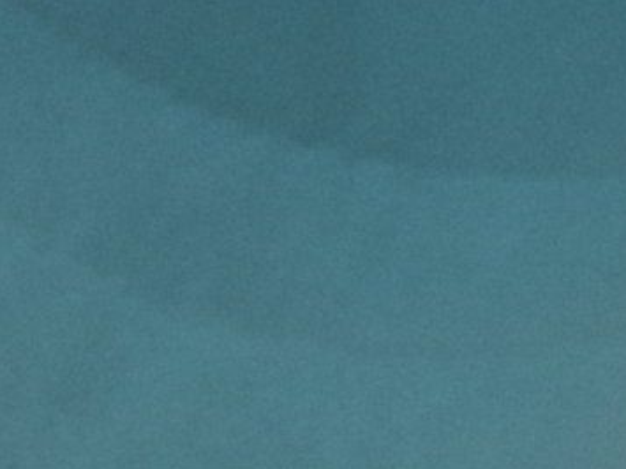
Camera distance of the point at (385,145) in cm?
approximately 21 centimeters
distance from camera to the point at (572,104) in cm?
approximately 20 centimeters
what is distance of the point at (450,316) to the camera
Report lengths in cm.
approximately 23 centimeters
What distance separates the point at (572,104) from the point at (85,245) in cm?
approximately 8 centimeters
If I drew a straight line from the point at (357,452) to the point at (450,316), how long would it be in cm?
approximately 3 centimeters
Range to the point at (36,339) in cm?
approximately 25 centimeters
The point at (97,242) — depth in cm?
approximately 23 centimeters
